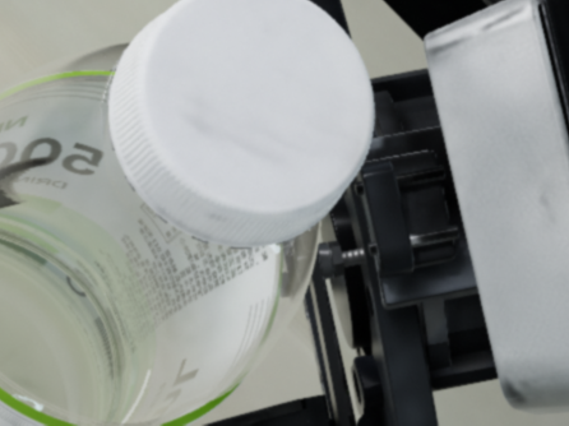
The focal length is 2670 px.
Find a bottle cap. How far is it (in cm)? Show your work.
Position in the image: (277, 73)
Opposite edges: (149, 206), (335, 20)
Size in the image = sqrt((335 - 149)^2 + (206 - 20)^2) = 263 px
Real size ≈ 4.1 cm
Depth = focal length * real size / size in the image = 2670 * 4.1 / 263 = 41.6 cm
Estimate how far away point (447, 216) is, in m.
0.509
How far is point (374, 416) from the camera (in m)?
0.535
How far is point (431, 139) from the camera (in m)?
0.517
